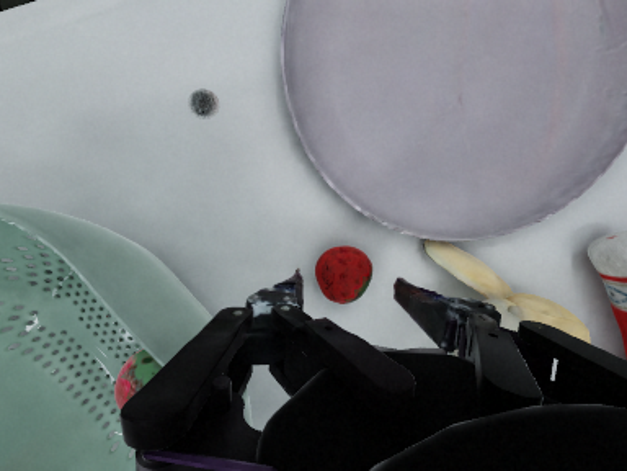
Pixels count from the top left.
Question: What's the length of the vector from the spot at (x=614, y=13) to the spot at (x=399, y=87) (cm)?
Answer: 16.5

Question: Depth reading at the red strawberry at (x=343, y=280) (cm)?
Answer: 18.0

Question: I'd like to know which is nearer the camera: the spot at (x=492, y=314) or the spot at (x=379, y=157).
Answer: spot at (x=492, y=314)

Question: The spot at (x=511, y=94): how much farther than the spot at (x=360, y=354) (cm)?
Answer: 13.5

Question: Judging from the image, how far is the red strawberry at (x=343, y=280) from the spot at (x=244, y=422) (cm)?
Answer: 12.7

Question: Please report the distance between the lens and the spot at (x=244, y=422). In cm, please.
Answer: 6.0

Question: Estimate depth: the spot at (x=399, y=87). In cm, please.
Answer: 19.7

